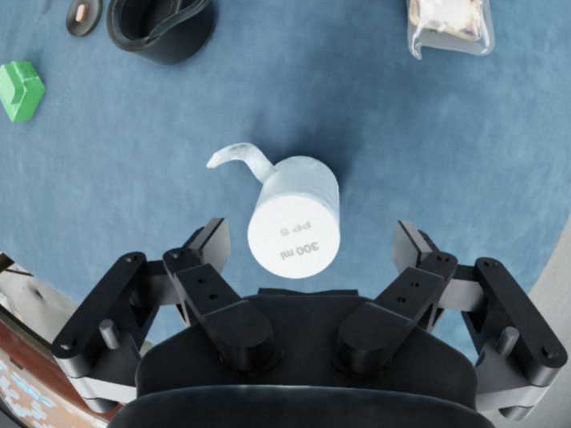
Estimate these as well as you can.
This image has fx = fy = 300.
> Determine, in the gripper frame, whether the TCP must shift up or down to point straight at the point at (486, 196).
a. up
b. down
b
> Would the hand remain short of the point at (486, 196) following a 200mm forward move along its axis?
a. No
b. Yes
a
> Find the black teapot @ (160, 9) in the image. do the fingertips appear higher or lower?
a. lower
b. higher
a
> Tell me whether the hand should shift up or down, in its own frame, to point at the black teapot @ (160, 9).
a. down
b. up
b
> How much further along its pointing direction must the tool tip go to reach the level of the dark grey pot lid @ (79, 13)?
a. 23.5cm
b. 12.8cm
b
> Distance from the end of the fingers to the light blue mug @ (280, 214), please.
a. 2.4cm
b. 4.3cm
b
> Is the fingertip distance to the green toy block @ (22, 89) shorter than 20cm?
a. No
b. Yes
a
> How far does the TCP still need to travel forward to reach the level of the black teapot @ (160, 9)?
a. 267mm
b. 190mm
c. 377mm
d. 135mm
d
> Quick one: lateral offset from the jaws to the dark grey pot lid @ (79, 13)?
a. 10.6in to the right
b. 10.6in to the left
b
